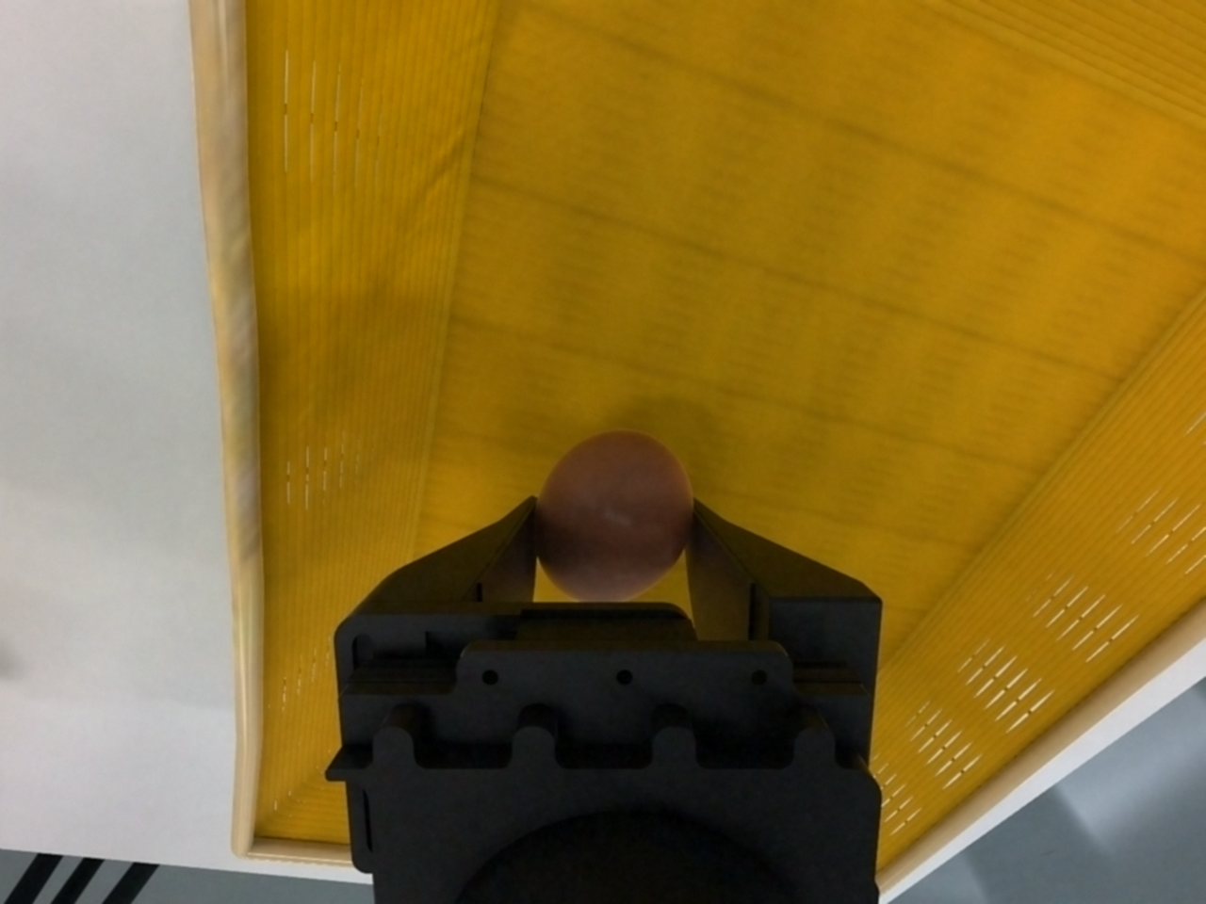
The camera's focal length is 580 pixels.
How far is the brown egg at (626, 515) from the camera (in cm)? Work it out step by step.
Physical size ≈ 4.4 cm
Edge pixels: (535, 515), (692, 515)
Apparent size = 692 − 535 = 157 px
Depth = focal length × physical size ÷ apparent size = 580 × 4.4 ÷ 157 = 16.3 cm
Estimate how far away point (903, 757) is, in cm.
30.3
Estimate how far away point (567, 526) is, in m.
0.154
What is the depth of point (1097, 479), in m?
0.232
